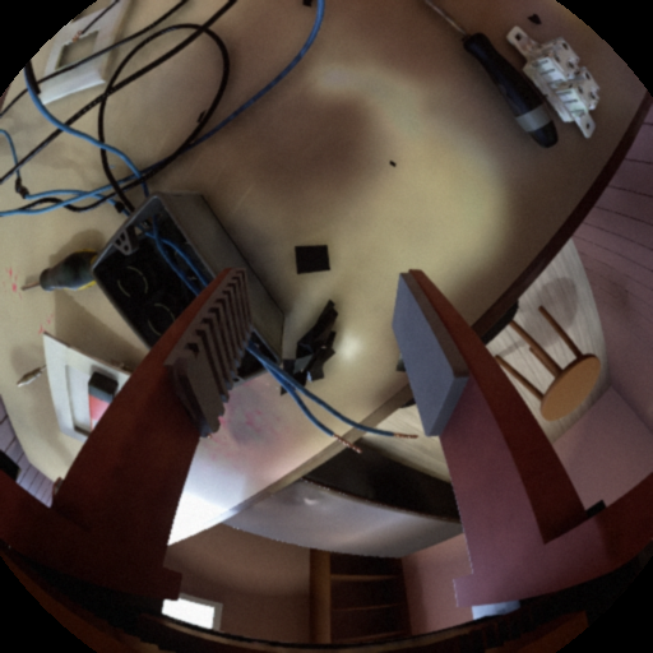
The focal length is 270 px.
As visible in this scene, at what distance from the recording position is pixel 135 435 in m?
0.028

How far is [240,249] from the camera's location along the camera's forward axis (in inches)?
6.11

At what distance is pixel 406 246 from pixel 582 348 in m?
1.903

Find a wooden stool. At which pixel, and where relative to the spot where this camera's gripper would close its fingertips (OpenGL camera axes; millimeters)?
(572, 381), offset (900, -211, -630)

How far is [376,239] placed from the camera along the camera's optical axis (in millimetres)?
154

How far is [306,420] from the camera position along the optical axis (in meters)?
0.228

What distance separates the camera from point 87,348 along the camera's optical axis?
7.45 inches

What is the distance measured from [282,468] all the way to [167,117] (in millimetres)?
323

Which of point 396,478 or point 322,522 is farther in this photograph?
point 396,478

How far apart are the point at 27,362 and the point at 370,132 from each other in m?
0.446

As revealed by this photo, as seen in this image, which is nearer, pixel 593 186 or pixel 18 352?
pixel 593 186

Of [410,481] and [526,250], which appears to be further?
[410,481]

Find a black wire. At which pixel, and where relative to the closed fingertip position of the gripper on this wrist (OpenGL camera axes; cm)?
(214, 105), offset (-6.1, 11.5, -3.1)

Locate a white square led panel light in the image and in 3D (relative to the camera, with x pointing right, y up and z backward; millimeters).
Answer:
(69,360), at (-211, -28, -155)

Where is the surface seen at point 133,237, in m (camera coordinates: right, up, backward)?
(-0.094, 0.043, -0.106)

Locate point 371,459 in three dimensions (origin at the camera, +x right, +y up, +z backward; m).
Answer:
(0.247, -0.727, -1.366)

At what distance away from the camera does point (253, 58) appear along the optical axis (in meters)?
0.097

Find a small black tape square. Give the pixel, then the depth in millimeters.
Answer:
(304,264), 159 millimeters

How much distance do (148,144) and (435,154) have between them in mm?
172

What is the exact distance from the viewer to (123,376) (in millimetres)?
174

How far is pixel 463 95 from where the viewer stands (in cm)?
10.7
